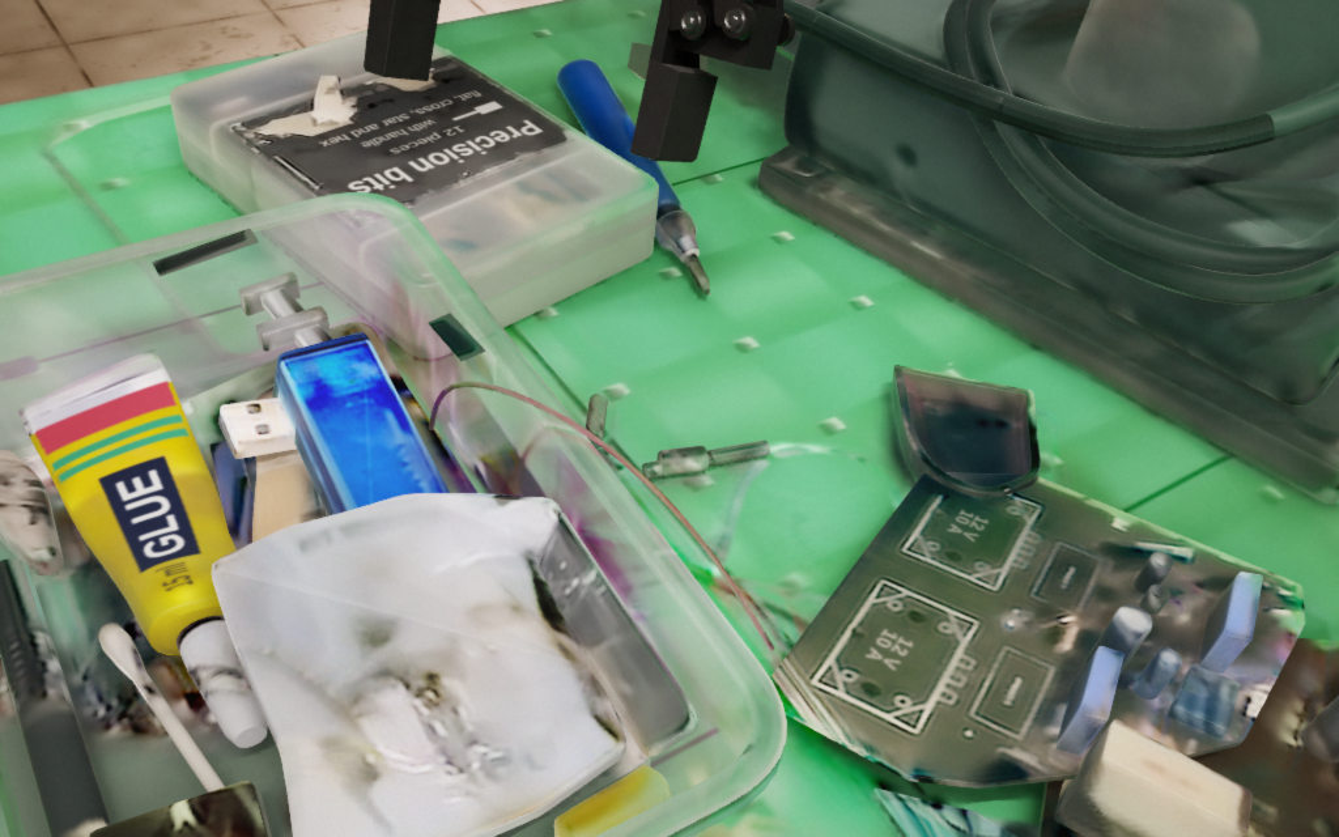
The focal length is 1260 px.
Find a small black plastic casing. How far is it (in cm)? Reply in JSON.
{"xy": [1003, 432], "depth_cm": 31.4}
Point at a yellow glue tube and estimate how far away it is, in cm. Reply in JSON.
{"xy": [160, 515], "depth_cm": 24.3}
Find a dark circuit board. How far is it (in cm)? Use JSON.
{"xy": [957, 606], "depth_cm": 25.7}
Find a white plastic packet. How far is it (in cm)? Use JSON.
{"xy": [338, 617], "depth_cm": 21.3}
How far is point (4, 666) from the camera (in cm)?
22.7
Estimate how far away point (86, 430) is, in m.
0.268
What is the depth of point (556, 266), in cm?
33.0
